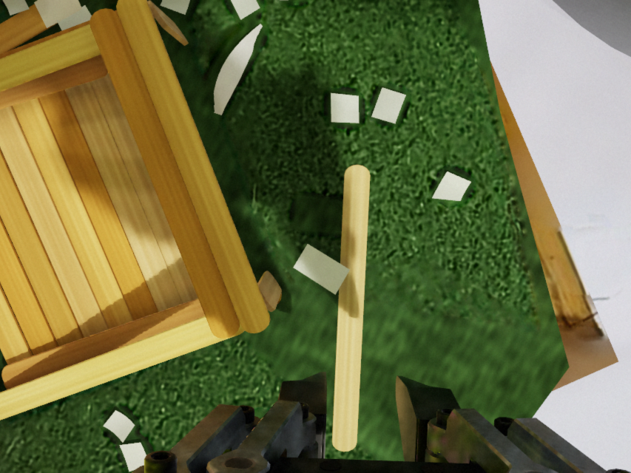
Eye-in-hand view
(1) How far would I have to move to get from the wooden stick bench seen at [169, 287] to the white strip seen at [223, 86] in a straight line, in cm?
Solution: 7.7 cm
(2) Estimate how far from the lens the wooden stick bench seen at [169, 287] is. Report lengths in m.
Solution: 0.263 m
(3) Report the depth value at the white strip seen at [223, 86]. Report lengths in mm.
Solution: 258 mm
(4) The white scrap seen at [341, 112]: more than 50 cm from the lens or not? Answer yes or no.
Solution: no
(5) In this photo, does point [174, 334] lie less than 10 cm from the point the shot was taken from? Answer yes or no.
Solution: no
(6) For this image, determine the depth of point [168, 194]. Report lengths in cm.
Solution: 22.4 cm
